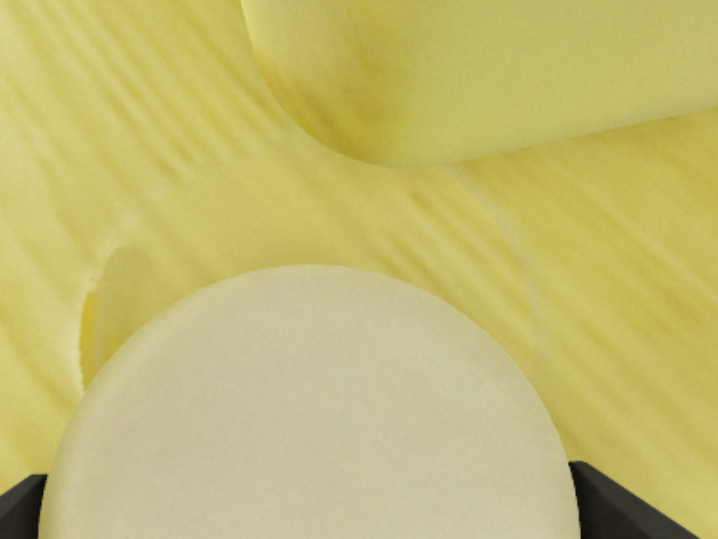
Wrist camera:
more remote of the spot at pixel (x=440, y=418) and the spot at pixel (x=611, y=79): the spot at pixel (x=611, y=79)
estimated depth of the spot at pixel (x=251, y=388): 4.1 inches
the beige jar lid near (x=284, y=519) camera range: 3.8 inches
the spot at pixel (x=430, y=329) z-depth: 4.3 inches
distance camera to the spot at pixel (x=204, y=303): 4.3 inches
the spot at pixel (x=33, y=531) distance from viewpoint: 3.7 inches
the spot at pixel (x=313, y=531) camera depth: 3.8 inches
